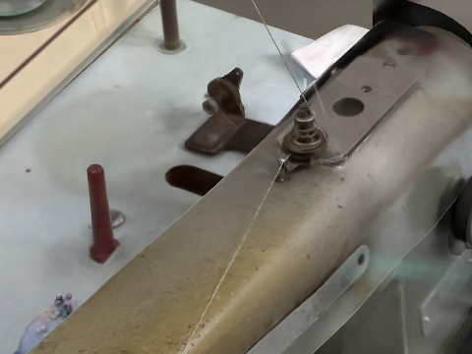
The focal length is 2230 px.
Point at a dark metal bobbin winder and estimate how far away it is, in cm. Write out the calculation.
Pixel: (229, 138)
Opposite edges: (182, 149), (244, 107)
Apparent span = sqrt((244 - 182)^2 + (149 - 107)^2) = 75 px
Real span ≈ 5.5 cm
Depth = focal length * real span / apparent span = 2230 * 5.5 / 75 = 163.5 cm
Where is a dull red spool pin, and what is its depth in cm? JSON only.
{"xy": [101, 223], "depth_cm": 148.3}
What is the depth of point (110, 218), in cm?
148.9
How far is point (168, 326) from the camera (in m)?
1.13
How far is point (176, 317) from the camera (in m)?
1.13
